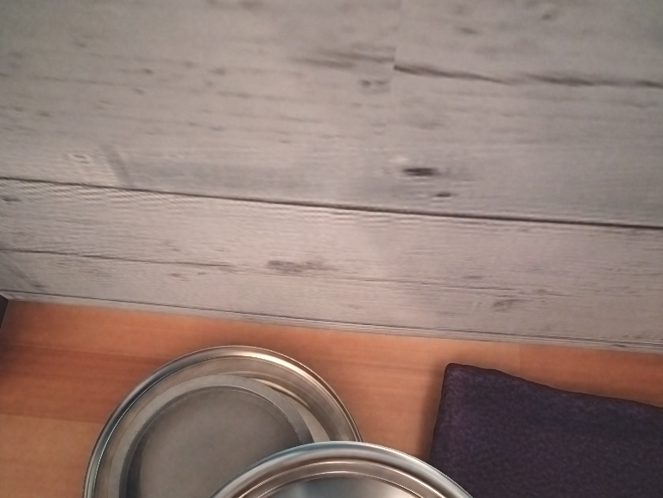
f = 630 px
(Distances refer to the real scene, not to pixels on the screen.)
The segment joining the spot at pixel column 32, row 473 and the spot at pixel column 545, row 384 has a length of 21 cm.
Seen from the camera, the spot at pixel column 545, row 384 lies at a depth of 26 cm.
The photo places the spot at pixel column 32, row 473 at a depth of 25 cm.
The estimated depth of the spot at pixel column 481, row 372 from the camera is 25 cm.
